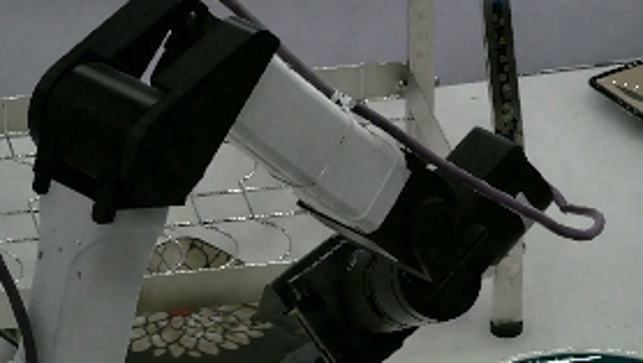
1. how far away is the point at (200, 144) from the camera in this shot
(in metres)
2.60 m
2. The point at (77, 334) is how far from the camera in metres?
2.62 m
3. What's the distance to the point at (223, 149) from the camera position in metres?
3.42 m
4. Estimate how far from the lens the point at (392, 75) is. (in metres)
3.38 m
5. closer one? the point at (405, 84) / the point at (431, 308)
the point at (431, 308)
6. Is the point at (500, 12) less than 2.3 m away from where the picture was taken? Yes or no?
no
